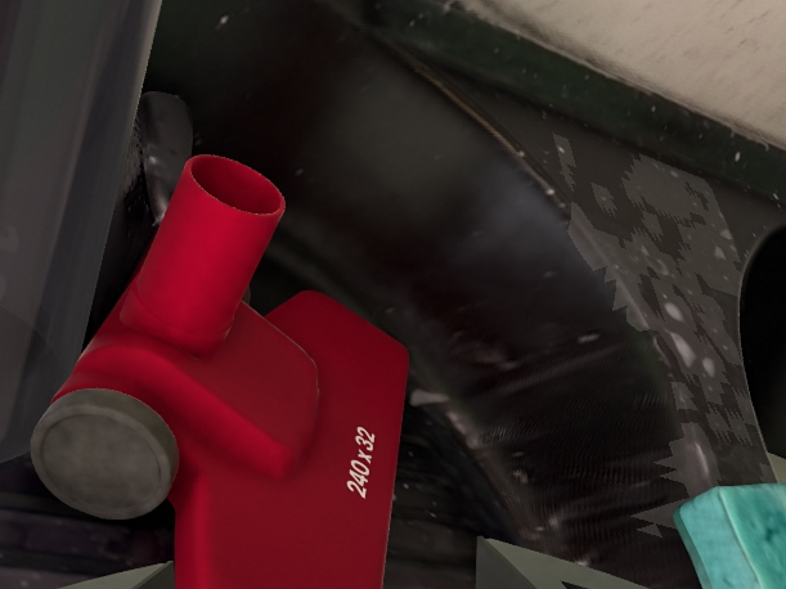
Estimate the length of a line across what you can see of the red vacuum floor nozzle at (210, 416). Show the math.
True size ≈ 14.2 cm
Opposite edges: (87, 346), (390, 519)
Apparent size = √((390 − 87)² + (519 − 346)²) = 349 px
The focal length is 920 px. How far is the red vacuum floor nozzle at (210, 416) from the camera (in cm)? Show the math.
Depth = focal length × true size ÷ apparent size = 920 × 14.2 ÷ 349 = 37.4 cm
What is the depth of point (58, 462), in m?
0.337
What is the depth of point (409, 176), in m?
0.517
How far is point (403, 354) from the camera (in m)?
0.494
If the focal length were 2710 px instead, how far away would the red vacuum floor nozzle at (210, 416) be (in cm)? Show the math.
Depth = focal length × true size ÷ apparent size = 2710 × 14.2 ÷ 349 = 110.3 cm
